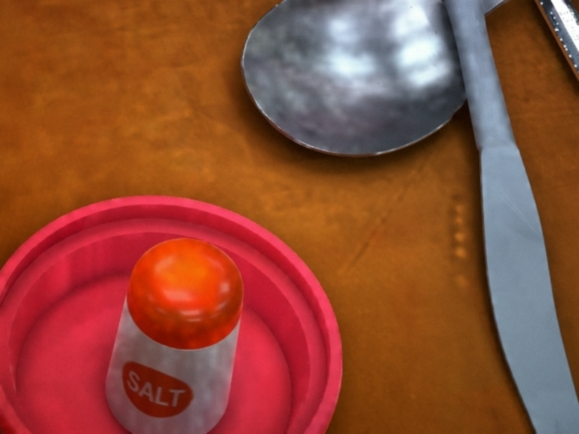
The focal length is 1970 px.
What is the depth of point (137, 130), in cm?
59.3
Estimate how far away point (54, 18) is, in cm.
61.4
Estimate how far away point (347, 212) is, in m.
0.588
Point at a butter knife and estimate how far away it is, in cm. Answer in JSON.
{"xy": [557, 405], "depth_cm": 55.6}
